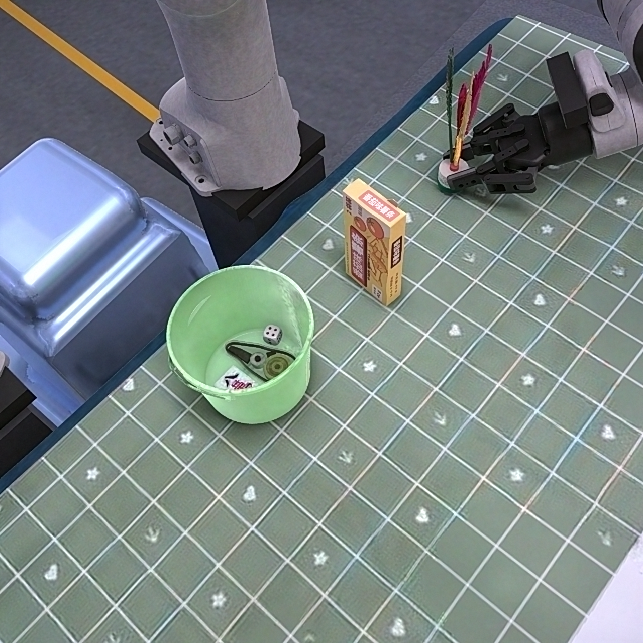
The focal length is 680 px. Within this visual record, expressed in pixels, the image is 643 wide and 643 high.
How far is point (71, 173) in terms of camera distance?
925 millimetres

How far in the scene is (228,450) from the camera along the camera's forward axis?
2.417 ft

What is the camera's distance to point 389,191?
2.963ft

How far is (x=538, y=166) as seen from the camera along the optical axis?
32.53 inches

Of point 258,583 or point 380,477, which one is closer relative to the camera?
point 258,583

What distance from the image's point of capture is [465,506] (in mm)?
686

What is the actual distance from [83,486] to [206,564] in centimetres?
16.2

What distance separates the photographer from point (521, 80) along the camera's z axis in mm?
990

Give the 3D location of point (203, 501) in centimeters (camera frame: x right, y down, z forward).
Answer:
(-12.3, 18.7, 71.0)

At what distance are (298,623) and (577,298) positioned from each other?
0.473 m

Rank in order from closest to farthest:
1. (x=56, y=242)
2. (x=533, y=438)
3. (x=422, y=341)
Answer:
(x=533, y=438)
(x=422, y=341)
(x=56, y=242)

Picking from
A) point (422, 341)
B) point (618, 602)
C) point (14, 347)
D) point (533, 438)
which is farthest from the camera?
point (14, 347)

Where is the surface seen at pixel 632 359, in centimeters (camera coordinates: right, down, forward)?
(34.3, 4.2, 75.3)

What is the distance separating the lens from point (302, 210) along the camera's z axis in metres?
0.900

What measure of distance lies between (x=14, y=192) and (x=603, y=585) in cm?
84.1

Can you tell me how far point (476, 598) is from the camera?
64.2cm

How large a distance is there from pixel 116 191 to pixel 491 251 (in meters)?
0.492

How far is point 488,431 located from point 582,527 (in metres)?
0.129

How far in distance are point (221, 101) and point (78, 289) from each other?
1.038ft

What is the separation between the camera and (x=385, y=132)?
95.9cm

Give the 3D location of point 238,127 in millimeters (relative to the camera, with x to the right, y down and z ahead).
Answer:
(-100, -233, 822)

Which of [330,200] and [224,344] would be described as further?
[330,200]

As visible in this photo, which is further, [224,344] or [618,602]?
[224,344]
